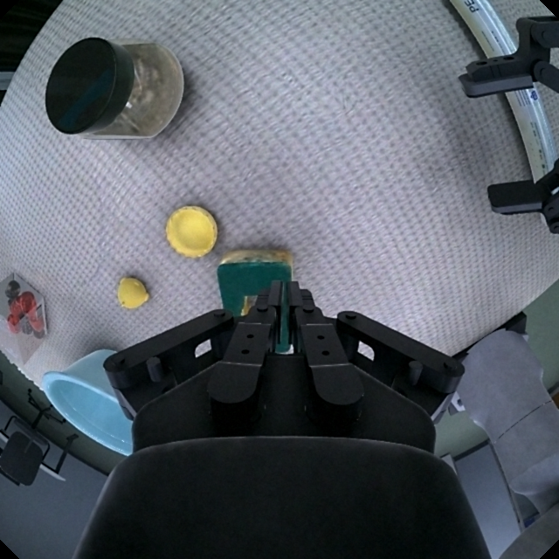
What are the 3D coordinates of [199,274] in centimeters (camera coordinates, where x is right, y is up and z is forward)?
(-8.5, 0.5, 27.0)

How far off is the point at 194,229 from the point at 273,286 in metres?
0.134

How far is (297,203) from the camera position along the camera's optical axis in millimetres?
231

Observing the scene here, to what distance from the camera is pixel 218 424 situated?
5.7cm

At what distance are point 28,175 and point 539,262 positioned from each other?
70.0 centimetres

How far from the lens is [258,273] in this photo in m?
0.231

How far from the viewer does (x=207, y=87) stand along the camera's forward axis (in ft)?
0.581

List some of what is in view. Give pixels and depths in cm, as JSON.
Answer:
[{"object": "small yellow cup", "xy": [186, 239], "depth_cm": 24.2}, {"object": "glass jar", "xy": [162, 72], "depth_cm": 12.3}]

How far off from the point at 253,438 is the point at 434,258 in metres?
0.288

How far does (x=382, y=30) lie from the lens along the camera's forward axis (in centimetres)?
14.3

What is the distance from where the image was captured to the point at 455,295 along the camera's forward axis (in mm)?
278

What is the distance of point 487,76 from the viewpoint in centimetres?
6.8

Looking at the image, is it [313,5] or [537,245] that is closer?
[313,5]

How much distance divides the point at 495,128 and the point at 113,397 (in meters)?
0.523

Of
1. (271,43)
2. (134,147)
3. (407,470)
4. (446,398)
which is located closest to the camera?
(407,470)

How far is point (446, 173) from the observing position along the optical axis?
0.207 metres

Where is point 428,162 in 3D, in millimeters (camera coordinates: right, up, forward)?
(140, 111, 204)

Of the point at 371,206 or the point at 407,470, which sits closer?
the point at 407,470
